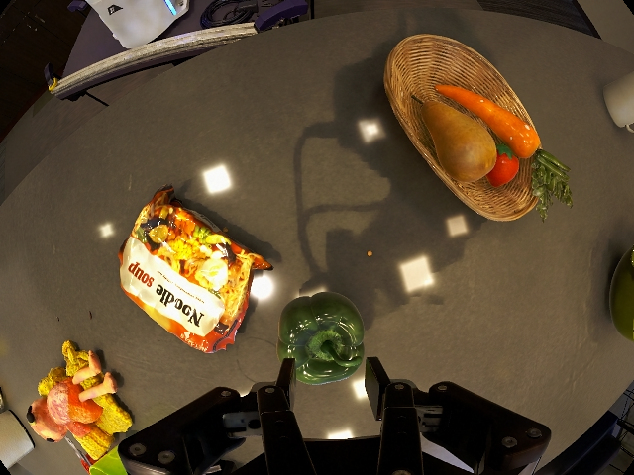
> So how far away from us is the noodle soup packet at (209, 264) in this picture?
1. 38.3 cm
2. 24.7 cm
2
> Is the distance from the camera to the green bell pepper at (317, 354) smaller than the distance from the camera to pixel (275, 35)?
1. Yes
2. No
1
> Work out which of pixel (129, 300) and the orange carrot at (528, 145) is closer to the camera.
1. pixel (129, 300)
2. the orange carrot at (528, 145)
2
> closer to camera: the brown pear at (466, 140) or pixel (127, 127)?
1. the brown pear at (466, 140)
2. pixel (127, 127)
1
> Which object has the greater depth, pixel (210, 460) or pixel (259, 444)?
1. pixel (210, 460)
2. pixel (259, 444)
2
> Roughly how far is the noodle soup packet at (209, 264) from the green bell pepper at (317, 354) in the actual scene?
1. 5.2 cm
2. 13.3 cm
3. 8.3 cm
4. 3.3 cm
2
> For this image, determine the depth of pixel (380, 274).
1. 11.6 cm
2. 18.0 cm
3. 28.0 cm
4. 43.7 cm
3
